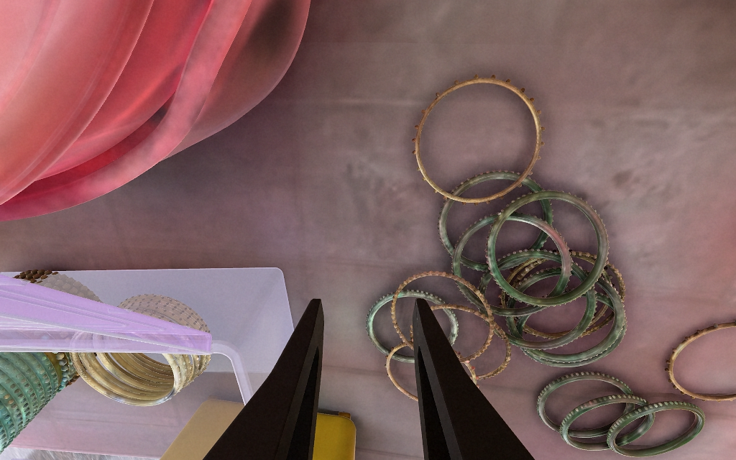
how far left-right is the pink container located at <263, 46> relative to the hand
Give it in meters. 0.025 m left.
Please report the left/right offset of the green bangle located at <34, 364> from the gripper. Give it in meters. 0.178 m left.
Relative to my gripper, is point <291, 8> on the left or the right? Left.
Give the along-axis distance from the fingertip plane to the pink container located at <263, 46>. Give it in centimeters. 2.1 cm.
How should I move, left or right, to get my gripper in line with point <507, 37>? Right.
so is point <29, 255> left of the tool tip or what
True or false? True.
